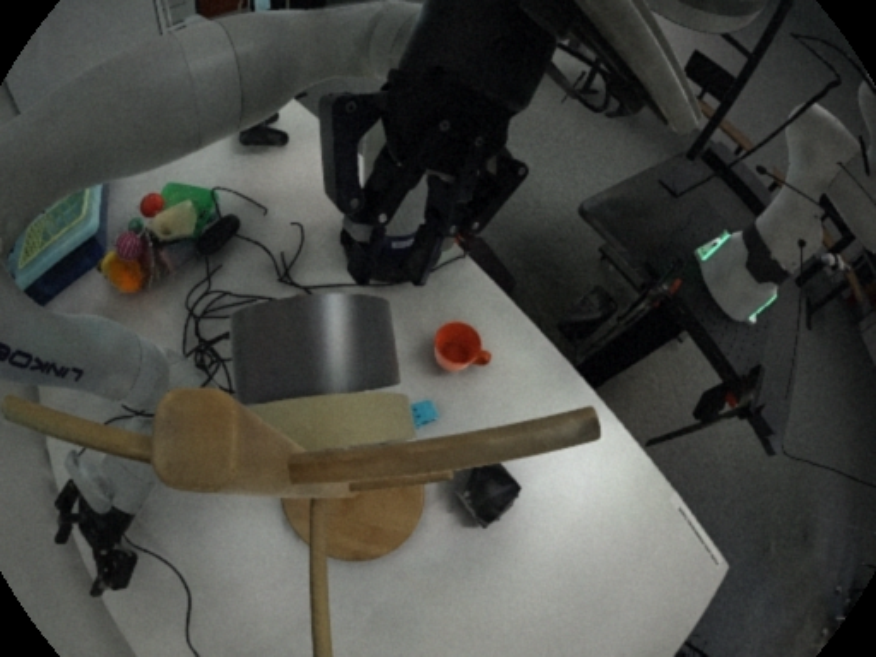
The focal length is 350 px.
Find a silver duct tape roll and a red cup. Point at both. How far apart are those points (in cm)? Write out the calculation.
Silver duct tape roll: pixel (325, 361), depth ≈ 15.5 cm
Red cup: pixel (454, 344), depth ≈ 45.8 cm
Gap in the image plane ≈ 7.4 cm
Depth gap = 45.8 − 15.5 = 30.3 cm
Total distance = √(gap in the image plane² + depth gap²) = √(7.4² + 30.3²) = 31.2 cm
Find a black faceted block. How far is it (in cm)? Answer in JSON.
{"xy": [491, 485], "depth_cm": 33.8}
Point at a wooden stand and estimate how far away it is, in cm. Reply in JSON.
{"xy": [226, 457], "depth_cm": 4.9}
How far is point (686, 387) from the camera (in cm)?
144.2
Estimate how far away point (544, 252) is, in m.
1.675
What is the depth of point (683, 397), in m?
1.410
